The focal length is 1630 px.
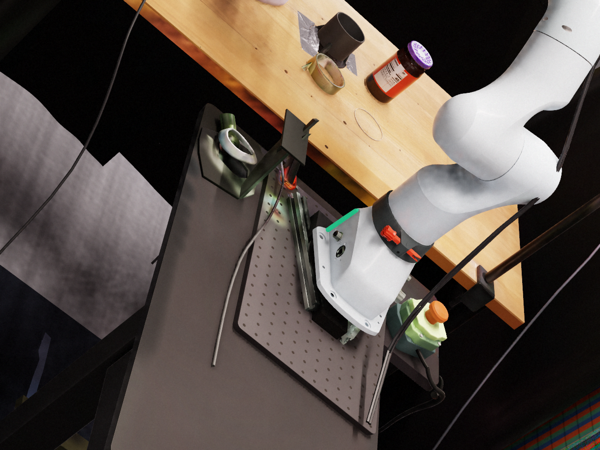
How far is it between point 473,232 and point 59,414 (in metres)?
1.043

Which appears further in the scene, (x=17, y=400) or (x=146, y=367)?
(x=17, y=400)

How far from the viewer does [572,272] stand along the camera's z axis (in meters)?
3.448

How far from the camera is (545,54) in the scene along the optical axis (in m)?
2.579

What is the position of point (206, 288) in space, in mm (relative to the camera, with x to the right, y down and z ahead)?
(-144, 99, 2531)

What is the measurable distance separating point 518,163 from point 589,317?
85.3cm

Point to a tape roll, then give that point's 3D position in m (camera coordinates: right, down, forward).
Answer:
(326, 60), at (0.053, -0.327, 3.236)

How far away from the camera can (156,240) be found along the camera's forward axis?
13.366 feet

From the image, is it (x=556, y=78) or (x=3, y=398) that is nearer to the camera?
(x=556, y=78)

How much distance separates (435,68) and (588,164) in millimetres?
528

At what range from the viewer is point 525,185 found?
2.624 m

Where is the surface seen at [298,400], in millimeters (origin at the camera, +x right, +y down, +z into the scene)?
(-2, 273, 2540)

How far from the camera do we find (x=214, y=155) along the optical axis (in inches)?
109.03

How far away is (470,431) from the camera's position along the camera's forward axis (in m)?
3.483

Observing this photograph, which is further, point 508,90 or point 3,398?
point 3,398

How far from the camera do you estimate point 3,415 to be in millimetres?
3313

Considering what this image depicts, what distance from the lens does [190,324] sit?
2.444 meters

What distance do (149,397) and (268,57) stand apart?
3.323 feet
